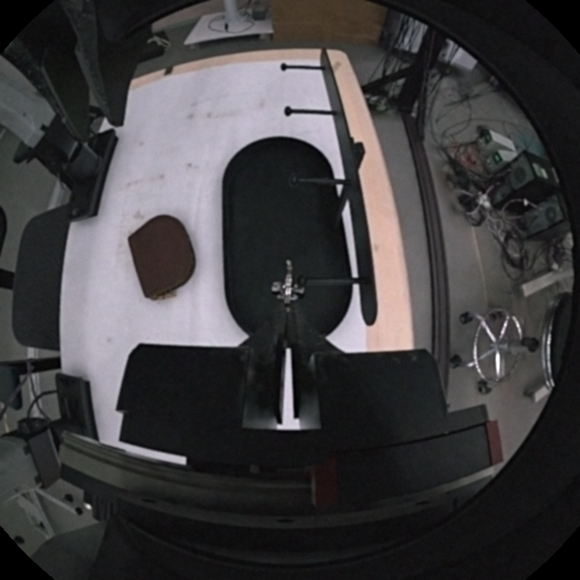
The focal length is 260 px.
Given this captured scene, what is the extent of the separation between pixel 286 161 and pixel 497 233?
1236mm

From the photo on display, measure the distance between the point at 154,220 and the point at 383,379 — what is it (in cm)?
36.8

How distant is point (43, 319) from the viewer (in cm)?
51.7

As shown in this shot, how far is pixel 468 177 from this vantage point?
41.13 inches

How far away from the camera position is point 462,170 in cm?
103.1

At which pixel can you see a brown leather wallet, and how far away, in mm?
(159, 236), 316 mm

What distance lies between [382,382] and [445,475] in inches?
0.71

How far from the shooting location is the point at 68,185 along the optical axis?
53.5 centimetres

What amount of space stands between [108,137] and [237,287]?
0.408 m

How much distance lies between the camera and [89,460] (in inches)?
1.11

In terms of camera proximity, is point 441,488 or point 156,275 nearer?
point 441,488

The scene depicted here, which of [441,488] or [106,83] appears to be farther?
[106,83]

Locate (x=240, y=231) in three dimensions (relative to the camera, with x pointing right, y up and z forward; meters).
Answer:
(-0.067, 0.079, 0.338)

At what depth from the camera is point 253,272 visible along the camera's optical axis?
329 mm

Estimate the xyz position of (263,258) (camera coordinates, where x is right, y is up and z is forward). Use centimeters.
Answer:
(-3.5, 4.1, 33.1)

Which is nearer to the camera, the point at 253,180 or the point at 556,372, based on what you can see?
the point at 253,180

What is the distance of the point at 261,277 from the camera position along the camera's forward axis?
0.328m

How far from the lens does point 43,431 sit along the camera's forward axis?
17.9 cm
